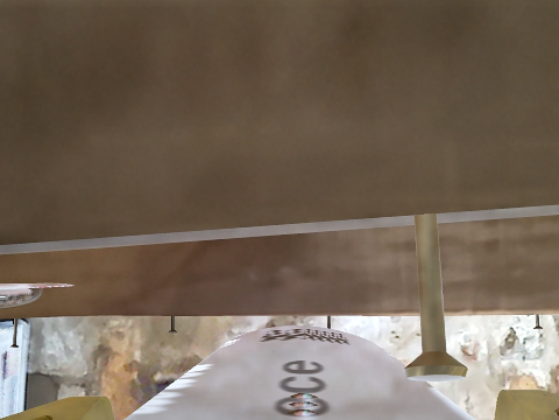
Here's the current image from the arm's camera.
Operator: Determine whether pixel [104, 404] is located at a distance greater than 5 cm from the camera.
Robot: Yes.
